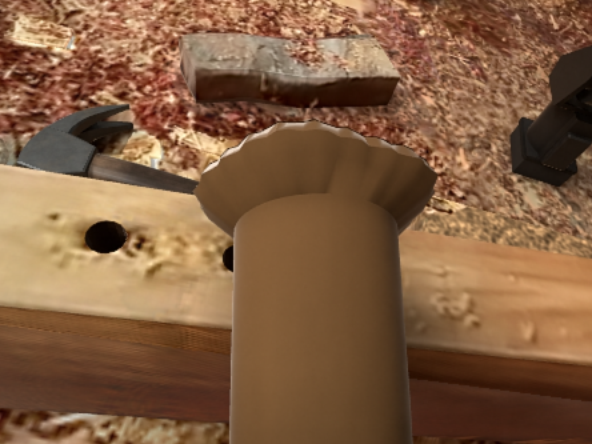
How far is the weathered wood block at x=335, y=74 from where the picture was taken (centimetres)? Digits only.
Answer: 42.4
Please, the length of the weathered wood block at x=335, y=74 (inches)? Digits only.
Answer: 8.6
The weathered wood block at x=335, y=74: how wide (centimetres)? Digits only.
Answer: 6.6
